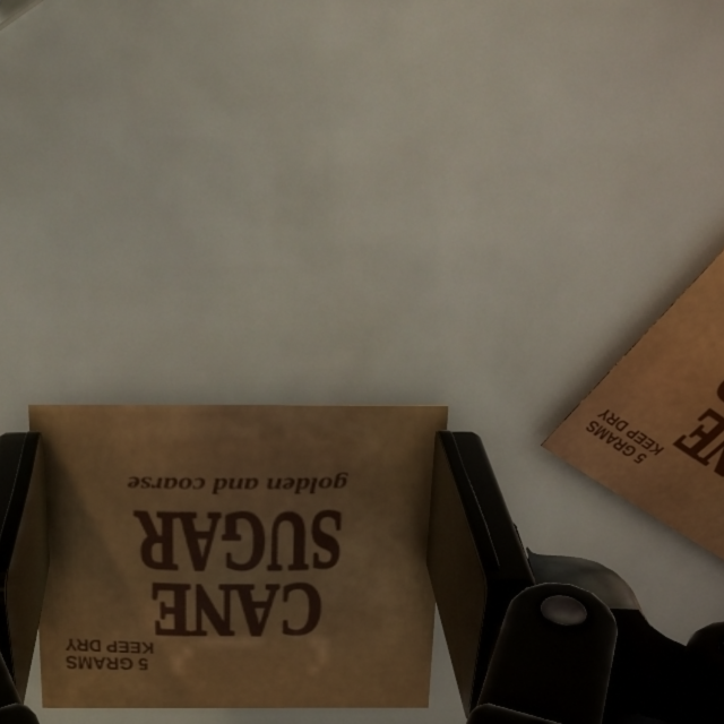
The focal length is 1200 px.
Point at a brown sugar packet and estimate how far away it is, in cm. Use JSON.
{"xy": [330, 497], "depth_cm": 17.5}
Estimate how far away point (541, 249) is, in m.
0.20
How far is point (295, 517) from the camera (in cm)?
17.5
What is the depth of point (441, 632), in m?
0.24
